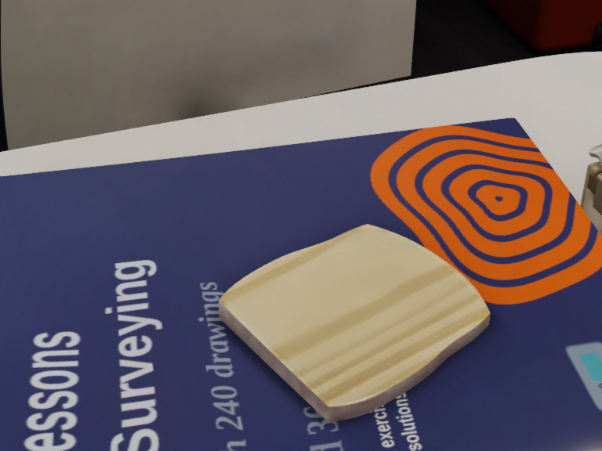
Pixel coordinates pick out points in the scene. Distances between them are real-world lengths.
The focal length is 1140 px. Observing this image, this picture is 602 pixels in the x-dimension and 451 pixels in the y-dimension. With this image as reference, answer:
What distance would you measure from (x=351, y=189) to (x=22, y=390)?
5.49 inches

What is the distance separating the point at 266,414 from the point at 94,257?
0.302 ft

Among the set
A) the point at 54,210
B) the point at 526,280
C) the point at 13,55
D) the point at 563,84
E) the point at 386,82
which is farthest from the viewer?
the point at 386,82

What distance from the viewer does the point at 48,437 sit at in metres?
0.308

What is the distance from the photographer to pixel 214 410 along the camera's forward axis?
31.5cm

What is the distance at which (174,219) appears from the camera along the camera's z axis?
38.9cm

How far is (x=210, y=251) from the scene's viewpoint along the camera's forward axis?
0.374 meters

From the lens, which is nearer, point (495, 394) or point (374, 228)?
point (495, 394)

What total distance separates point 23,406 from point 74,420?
0.016 meters

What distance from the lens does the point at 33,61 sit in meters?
1.837

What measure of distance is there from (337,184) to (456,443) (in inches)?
5.02

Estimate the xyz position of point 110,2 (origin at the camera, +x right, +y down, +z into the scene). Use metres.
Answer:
(-0.306, -0.360, 1.837)

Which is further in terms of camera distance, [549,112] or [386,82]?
[386,82]

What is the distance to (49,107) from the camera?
1894 millimetres

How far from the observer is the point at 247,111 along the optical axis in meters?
0.542

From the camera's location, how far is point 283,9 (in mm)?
1973

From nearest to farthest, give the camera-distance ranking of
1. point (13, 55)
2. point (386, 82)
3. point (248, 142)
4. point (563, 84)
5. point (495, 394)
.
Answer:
1. point (495, 394)
2. point (248, 142)
3. point (563, 84)
4. point (13, 55)
5. point (386, 82)

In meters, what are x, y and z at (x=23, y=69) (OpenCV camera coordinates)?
(-0.447, -0.252, 1.838)

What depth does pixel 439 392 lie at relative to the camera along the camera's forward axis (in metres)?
0.320

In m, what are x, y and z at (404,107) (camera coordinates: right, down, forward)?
(0.050, -0.057, 0.546)

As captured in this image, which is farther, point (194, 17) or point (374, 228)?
point (194, 17)

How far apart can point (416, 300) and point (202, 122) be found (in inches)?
8.56

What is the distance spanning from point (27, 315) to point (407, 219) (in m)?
0.130
